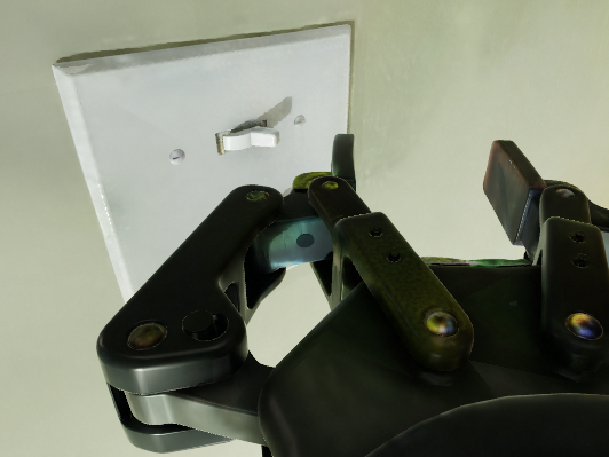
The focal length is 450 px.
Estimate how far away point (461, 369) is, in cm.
7.5
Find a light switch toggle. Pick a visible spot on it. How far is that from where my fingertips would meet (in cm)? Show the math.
Where the fingertips would meet: pixel (422, 156), depth: about 17.1 cm
Light switch toggle: pixel (258, 133), depth: about 19.4 cm
Forward = object depth - fingertip depth = 19.4 - 17.1 = 2.3 cm
Right of the fingertips: about -6.8 cm
Down from the fingertips: about -1.2 cm
Distance = sqrt(forward^2 + right^2 + down^2) = sqrt(2.3^2 + (-6.8)^2 + (-1.2)^2) = 7.3 cm
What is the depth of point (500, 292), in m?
0.093
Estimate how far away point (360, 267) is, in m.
0.091
